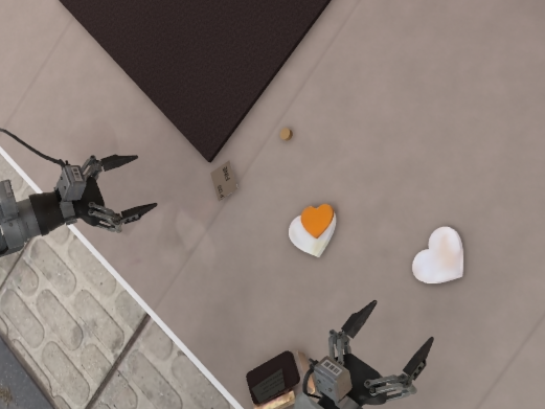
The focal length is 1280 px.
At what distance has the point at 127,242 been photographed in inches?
90.05

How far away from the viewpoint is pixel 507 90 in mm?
1892

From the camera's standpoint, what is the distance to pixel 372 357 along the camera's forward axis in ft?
6.288

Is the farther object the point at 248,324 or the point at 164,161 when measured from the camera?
the point at 164,161

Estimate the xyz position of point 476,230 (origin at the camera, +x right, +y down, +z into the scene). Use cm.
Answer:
(29.6, 3.8, 186.4)

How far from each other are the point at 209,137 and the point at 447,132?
46.7cm

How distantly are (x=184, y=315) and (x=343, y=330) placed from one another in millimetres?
499

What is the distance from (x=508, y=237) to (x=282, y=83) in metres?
0.524

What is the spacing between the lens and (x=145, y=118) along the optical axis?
233.8cm

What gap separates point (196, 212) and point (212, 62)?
0.894 ft

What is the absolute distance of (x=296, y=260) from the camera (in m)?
2.048

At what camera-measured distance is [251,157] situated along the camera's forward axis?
2160 millimetres

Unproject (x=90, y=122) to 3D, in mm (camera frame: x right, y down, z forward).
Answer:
(-345, -155, 2426)

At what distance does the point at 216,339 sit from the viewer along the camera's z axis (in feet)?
6.914

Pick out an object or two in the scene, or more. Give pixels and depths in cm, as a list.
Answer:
- white heart (308, 241): 203.3 cm
- doormat (191, 44): 230.3 cm
- orange heart (320, 222): 202.1 cm

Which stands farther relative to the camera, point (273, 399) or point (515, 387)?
point (273, 399)

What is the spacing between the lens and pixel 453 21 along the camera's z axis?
198.1cm

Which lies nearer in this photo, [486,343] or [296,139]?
[486,343]
